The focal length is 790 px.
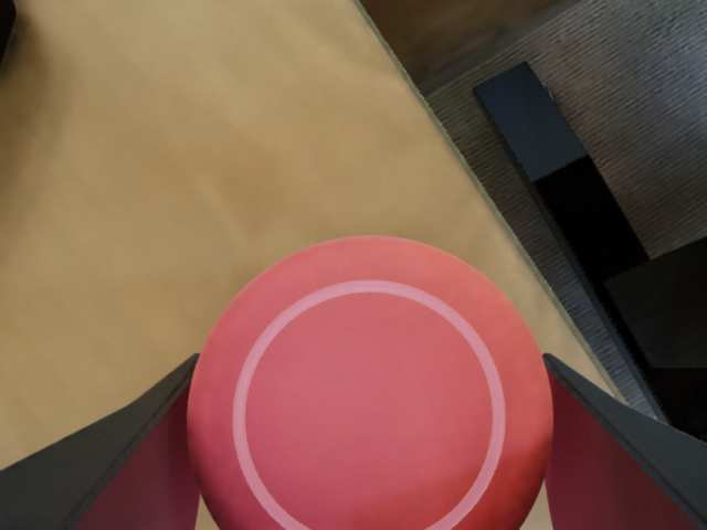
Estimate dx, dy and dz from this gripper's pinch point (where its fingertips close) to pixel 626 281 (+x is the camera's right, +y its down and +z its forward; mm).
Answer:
(251, -8, 590)

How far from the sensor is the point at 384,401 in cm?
11.8

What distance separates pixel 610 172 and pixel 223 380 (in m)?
0.943

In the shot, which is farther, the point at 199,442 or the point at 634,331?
the point at 634,331

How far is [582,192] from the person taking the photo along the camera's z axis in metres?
0.851

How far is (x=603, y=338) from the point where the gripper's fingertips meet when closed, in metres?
0.864

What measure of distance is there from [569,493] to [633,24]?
100.4 centimetres

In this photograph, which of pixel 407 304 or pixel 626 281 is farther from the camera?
pixel 626 281

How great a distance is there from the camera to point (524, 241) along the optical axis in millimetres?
982

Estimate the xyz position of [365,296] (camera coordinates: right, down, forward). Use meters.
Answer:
(0.002, 0.005, 0.121)

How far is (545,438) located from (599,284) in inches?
29.50

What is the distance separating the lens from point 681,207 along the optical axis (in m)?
0.978

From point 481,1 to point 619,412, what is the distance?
0.995 metres

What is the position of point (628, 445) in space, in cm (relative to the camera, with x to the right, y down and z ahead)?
(3.7, 2.5, 10.8)

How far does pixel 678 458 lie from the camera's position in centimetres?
10.3

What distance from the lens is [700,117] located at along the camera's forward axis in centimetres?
99.3

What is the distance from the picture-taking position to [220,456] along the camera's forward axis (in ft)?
0.384

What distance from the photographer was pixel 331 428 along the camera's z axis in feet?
0.385

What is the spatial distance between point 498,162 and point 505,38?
0.551ft

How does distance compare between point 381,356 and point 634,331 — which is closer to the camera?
point 381,356

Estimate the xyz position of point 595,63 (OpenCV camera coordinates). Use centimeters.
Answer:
(30.9, -25.7, 101.1)

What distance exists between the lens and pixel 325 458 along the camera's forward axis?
0.116 m

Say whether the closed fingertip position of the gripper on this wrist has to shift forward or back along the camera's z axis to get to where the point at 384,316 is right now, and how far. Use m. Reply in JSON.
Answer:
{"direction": "back", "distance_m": 0.031}

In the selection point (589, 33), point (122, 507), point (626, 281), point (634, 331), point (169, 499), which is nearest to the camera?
point (122, 507)

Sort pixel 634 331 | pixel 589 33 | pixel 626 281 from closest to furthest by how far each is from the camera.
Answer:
pixel 626 281
pixel 634 331
pixel 589 33

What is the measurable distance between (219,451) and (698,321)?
58.7 centimetres

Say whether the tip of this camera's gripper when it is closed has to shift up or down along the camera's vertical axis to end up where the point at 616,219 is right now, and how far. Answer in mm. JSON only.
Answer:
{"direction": "up", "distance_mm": 72}
